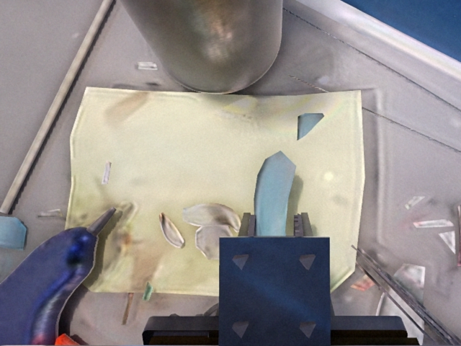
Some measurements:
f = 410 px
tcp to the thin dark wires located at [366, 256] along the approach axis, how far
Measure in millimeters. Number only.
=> 14
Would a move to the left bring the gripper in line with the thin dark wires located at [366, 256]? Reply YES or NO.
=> NO.
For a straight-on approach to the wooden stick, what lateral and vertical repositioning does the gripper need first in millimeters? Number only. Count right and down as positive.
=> -115, -106
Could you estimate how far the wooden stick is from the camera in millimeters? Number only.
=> 273
